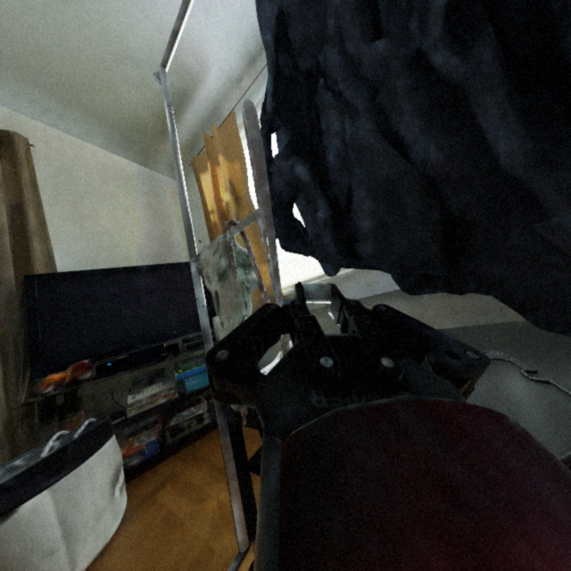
**Between the clothes hanger seen at x=497, y=355 and the spot at x=38, y=283, how far is it? Roughly is fine.**
The distance is about 204 centimeters.

**So how far is the rod seen at x=252, y=112 from the clothes rack seen at x=203, y=323? Roughly is fine.**
I get 51 centimeters.

**At what distance from the camera does the clothes hanger seen at x=497, y=355 appear? Roughly is fine.**
Estimated at 38 centimeters.

**Is the spot at x=99, y=533 nearer the camera than the spot at x=141, y=318, or is it the reverse?**
The spot at x=99, y=533, I think.

**If I'm looking through this camera, how far away is the spot at x=535, y=412? Roughly is fine.**
The camera is 23 centimeters from the spot at x=535, y=412.

**Depth-wise, the clothes rack seen at x=203, y=323 or the rod seen at x=252, y=112: which comes first?**
The rod is the nearer one.

**Ranking the spot at x=253, y=369 and the spot at x=66, y=404 by distance from the camera, which comes out farther?**
I think the spot at x=66, y=404.

**What is the distance between the camera and the spot at x=53, y=279? Roughly is fine.**
I'd estimate 107 centimeters.

